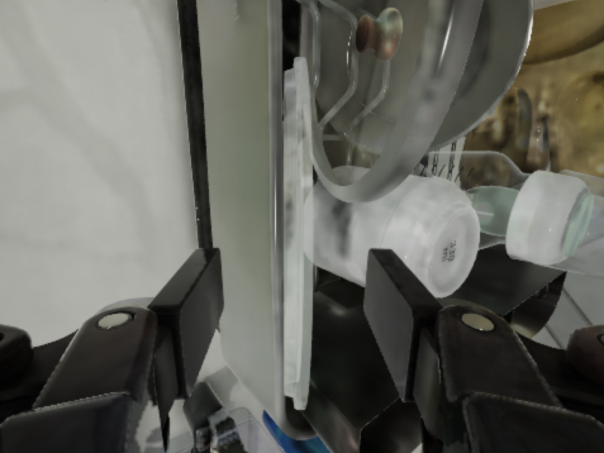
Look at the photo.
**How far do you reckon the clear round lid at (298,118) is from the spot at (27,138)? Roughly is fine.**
7 in

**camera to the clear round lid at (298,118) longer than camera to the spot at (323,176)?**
no

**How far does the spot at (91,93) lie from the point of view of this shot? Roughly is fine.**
7 in

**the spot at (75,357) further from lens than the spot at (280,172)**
no

